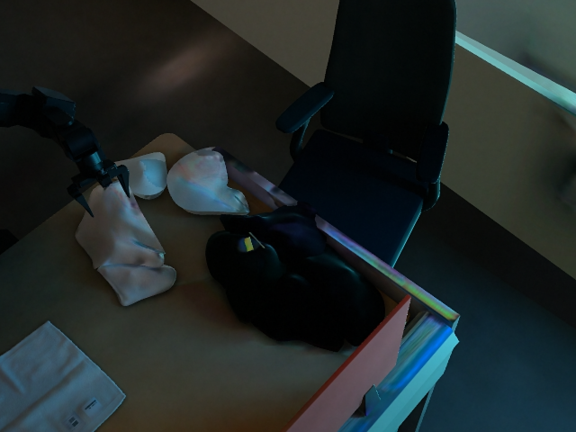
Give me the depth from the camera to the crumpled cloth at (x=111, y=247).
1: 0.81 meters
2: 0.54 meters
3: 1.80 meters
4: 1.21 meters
3: 1.80 meters
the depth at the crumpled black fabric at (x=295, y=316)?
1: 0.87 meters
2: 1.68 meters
2: 1.68 meters
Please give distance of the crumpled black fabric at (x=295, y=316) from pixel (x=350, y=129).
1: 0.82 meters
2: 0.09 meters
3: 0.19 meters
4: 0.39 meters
1: 0.82 meters
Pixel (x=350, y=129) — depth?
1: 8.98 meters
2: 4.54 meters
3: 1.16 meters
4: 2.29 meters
4: 2.29 meters
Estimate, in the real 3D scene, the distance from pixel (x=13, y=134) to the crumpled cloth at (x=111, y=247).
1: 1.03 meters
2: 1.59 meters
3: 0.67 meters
2: 1.59 meters
